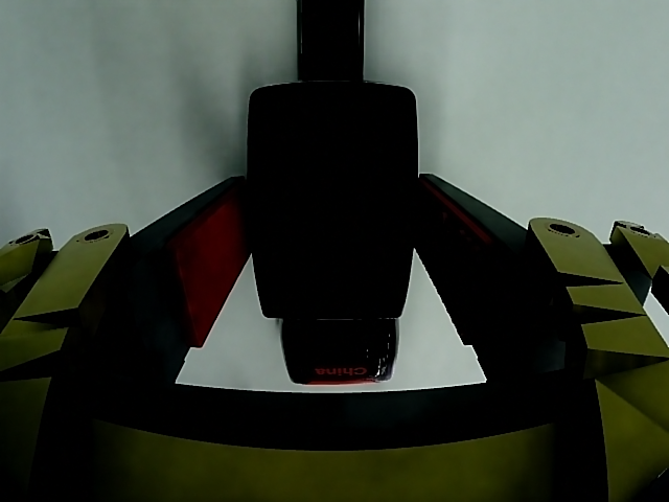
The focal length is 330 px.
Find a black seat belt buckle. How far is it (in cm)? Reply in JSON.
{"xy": [329, 220], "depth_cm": 9.0}
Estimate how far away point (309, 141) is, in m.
0.082
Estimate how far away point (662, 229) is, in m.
0.128
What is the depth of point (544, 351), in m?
0.043
